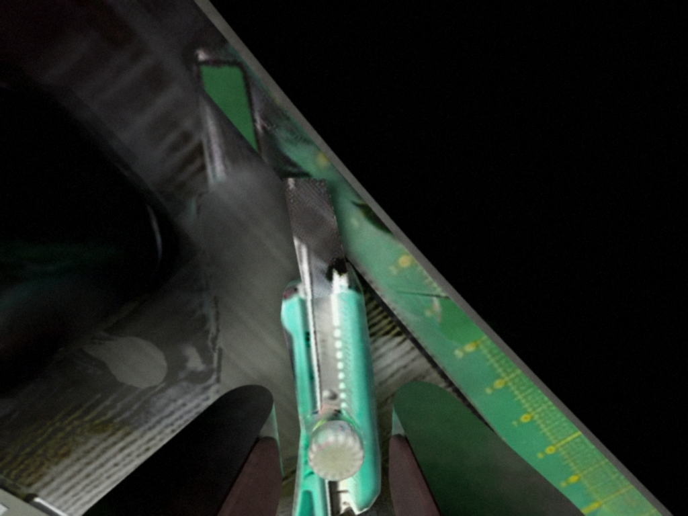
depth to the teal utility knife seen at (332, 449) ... 3.6 inches.
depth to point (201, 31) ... 3.0 inches.
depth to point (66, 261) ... 2.4 inches.
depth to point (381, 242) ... 3.7 inches.
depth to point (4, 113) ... 2.6 inches.
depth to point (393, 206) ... 1.6 inches.
